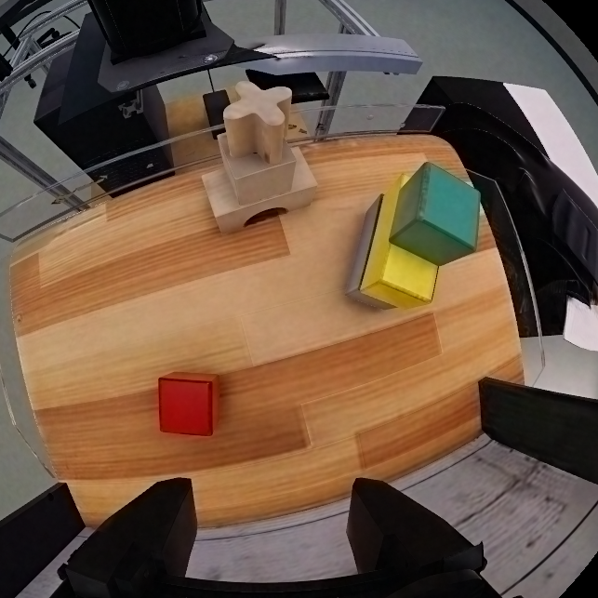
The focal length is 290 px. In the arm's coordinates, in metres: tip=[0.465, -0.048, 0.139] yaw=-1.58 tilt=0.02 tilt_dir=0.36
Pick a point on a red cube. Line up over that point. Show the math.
Red cube: at (201, 401)
Spot straight below the gripper: (268, 429)
Error right in the picture ~ -0.034 m
Error up in the picture ~ 0.025 m
Picture right, in the arm's axes = (cos(yaw), sin(yaw)) = (cos(-1.58), sin(-1.58)) = (-0.009, -1.000)
Picture up, in the arm's axes = (-sin(yaw), cos(yaw)) = (1.000, -0.009)
Move = error right * picture right + error up * picture up = -0.034 * (-0.009, -1.000) + 0.025 * (1.000, -0.009) = (0.025, 0.034) m
New position = tip + move = (0.465, -0.048) + (0.025, 0.034) = (0.490, -0.014) m
Length of the move = sqrt(0.025**2 + 0.034**2) = 0.042 m
Lined up before the move (within 0.02 m)? 0.042 >= 0.02, so no
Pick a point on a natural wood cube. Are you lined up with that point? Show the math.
Natural wood cube: at (249, 173)
Spot straight below the gripper: (268, 429)
Error right in the picture ~ -0.008 m
Error up in the picture ~ 0.130 m
Picture right, in the arm's axes = (cos(yaw), sin(yaw)) = (cos(-1.58), sin(-1.58)) = (-0.009, -1.000)
Picture up, in the arm's axes = (-sin(yaw), cos(yaw)) = (1.000, -0.009)
Move = error right * picture right + error up * picture up = -0.008 * (-0.009, -1.000) + 0.130 * (1.000, -0.009) = (0.130, 0.007) m
New position = tip + move = (0.465, -0.048) + (0.130, 0.007) = (0.595, -0.041) m
Length of the move = sqrt(0.130**2 + 0.007**2) = 0.130 m
Lined up (within 0.02 m)? 0.130 >= 0.02, so no
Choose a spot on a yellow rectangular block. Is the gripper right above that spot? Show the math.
Yellow rectangular block: at (403, 287)
Spot straight below the gripper: (268, 429)
Error right in the picture ~ 0.058 m
Error up in the picture ~ 0.079 m
Picture right, in the arm's axes = (cos(yaw), sin(yaw)) = (cos(-1.58), sin(-1.58)) = (-0.009, -1.000)
Picture up, in the arm's axes = (-sin(yaw), cos(yaw)) = (1.000, -0.009)
Move = error right * picture right + error up * picture up = 0.058 * (-0.009, -1.000) + 0.079 * (1.000, -0.009) = (0.078, -0.059) m
New position = tip + move = (0.465, -0.048) + (0.078, -0.059) = (0.543, -0.107) m
Length of the move = sqrt(0.078**2 + (-0.059)**2) = 0.098 m
Lined up (within 0.02 m)? 0.098 >= 0.02, so no
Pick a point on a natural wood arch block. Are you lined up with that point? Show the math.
Natural wood arch block: at (238, 214)
Spot straight below the gripper: (268, 429)
Error right in the picture ~ -0.016 m
Error up in the picture ~ 0.125 m
Picture right, in the arm's axes = (cos(yaw), sin(yaw)) = (cos(-1.58), sin(-1.58)) = (-0.009, -1.000)
Picture up, in the arm's axes = (-sin(yaw), cos(yaw)) = (1.000, -0.009)
Move = error right * picture right + error up * picture up = -0.016 * (-0.009, -1.000) + 0.125 * (1.000, -0.009) = (0.125, 0.015) m
New position = tip + move = (0.465, -0.048) + (0.125, 0.015) = (0.590, -0.033) m
Length of the move = sqrt(0.125**2 + 0.015**2) = 0.126 m
Lined up (within 0.02 m)? 0.126 >= 0.02, so no
